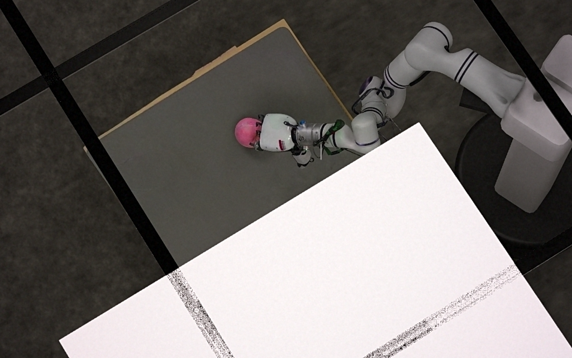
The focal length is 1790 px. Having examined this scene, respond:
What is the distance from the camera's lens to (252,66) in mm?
4697

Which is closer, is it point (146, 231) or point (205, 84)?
point (146, 231)

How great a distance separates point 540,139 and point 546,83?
1566 mm

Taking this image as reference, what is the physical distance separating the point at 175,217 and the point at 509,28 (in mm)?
2070

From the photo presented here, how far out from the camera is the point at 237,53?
15.443 feet

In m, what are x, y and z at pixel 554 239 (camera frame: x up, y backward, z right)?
(-0.085, -2.548, 0.383)

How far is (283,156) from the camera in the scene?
4.629 m

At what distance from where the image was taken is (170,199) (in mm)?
4599

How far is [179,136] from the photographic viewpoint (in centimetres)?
464.6

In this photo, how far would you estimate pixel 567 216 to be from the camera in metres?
5.154

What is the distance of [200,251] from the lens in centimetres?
456.2

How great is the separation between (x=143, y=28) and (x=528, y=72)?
569 millimetres

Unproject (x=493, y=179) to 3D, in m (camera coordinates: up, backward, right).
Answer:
(-0.001, -5.186, 0.601)

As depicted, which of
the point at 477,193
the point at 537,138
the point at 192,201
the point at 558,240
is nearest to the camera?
the point at 558,240

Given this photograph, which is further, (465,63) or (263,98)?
(263,98)

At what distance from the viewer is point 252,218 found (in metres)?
4.585

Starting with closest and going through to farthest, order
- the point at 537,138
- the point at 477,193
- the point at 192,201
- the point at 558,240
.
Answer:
the point at 558,240, the point at 537,138, the point at 192,201, the point at 477,193

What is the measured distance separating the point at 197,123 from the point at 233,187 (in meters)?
0.198

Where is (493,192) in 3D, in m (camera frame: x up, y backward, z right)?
(-0.038, -5.175, 0.600)

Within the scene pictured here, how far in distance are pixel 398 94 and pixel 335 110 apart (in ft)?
1.004

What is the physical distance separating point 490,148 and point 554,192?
22.6 cm

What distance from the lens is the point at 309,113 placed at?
15.292ft

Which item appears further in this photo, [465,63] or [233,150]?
[233,150]
